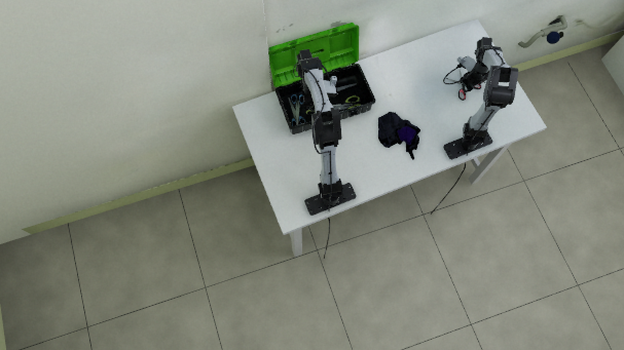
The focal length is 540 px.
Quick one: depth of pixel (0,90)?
1.7 m.

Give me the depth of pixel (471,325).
2.7 m.

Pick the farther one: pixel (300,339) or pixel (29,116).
Pixel (300,339).

